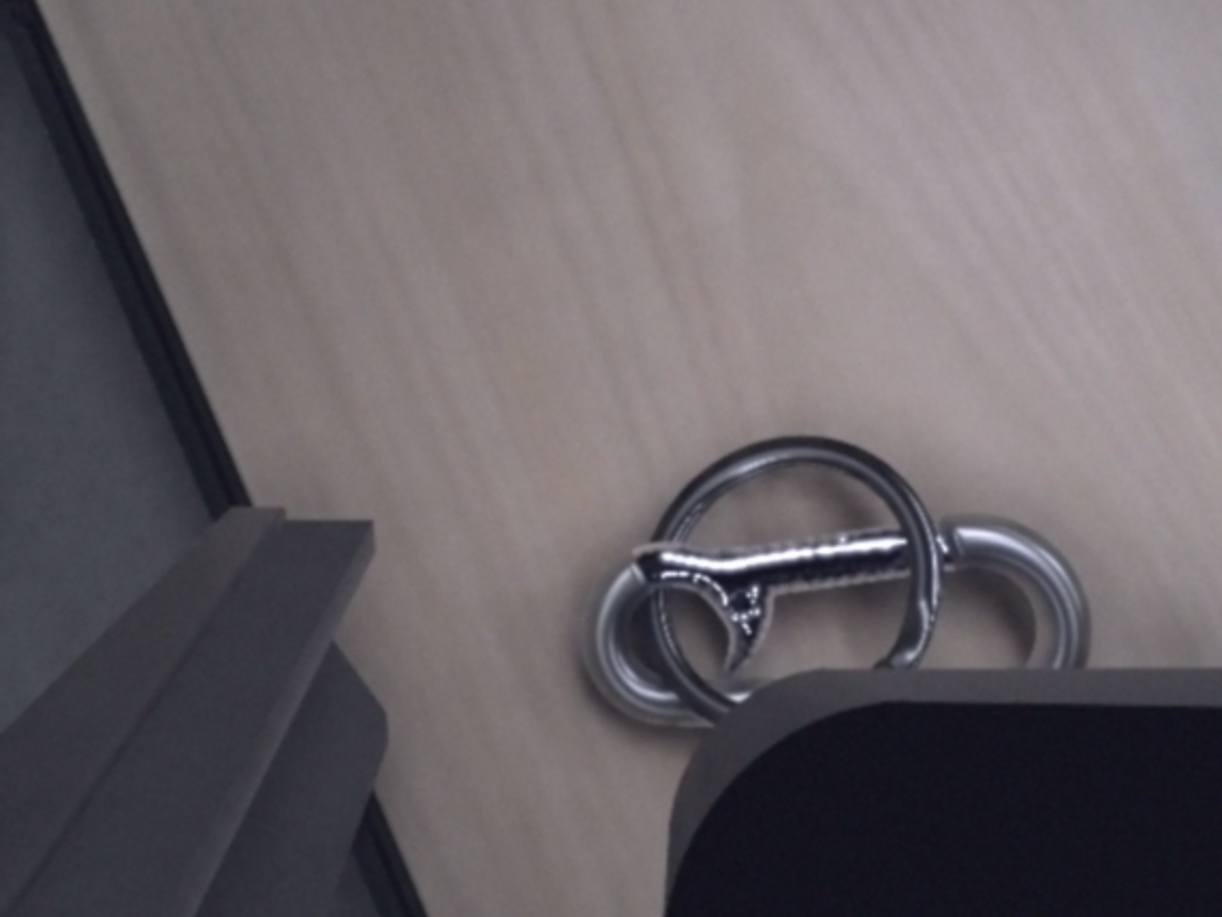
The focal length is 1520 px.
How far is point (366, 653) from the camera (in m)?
0.15
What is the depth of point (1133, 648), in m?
0.15
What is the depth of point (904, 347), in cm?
15.6
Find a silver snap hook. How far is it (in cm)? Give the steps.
Location: (612, 659)
Edge pixels: (585, 606), (1042, 535)
Size in the image = √((1042 − 585)² + (606 − 535)²) = 462 px
True size ≈ 4.4 cm
Distance = focal length × true size / size in the image = 1520 × 4.4 / 462 = 14.5 cm
